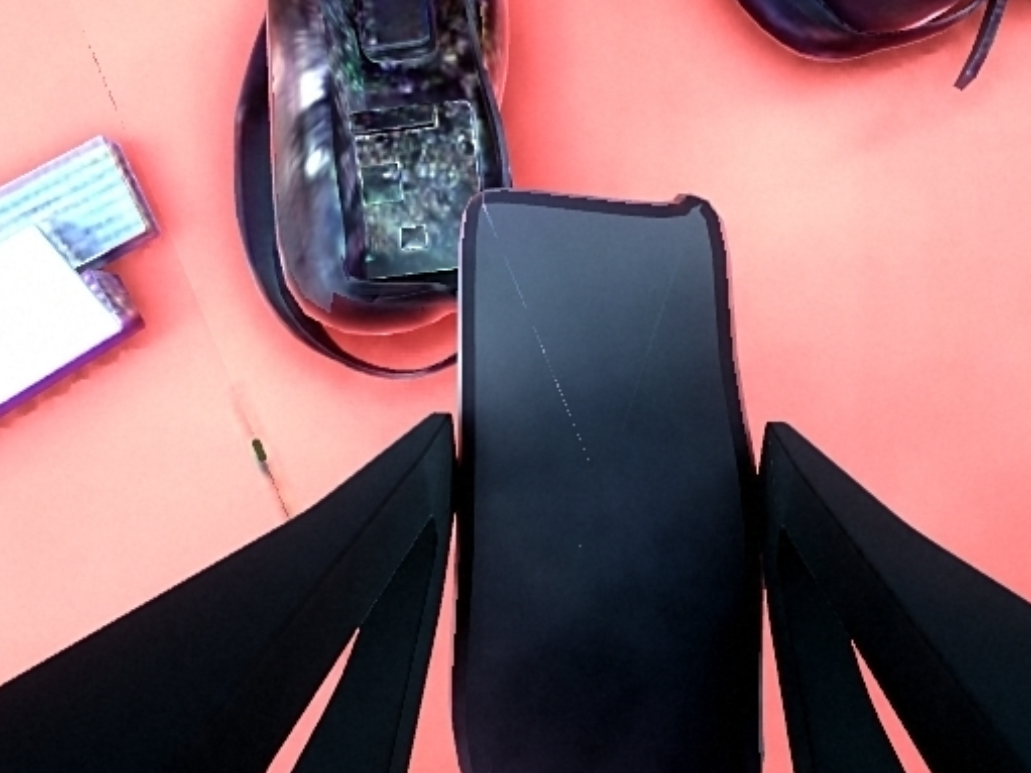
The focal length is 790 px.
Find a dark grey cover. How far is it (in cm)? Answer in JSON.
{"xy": [561, 517], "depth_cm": 10.7}
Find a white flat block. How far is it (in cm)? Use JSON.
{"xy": [35, 315], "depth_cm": 19.3}
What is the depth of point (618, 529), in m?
0.11
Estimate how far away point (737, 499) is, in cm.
10.6
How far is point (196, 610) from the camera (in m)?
0.06
